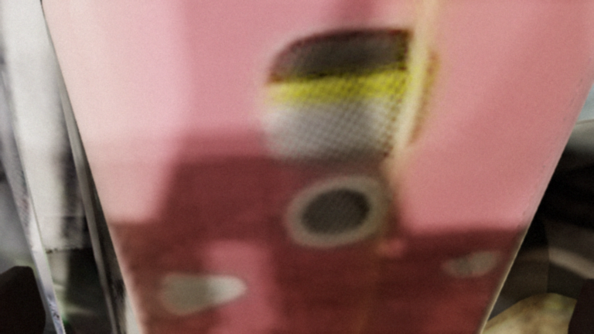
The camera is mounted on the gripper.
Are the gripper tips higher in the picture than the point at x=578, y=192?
No.
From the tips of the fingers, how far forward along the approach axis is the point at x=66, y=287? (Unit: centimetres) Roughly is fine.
4 cm.
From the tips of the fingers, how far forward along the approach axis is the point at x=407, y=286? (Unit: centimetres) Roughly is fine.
1 cm.
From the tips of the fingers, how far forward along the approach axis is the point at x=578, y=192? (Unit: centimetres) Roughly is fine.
4 cm.
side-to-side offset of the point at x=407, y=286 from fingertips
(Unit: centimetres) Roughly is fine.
Right: 2 cm.
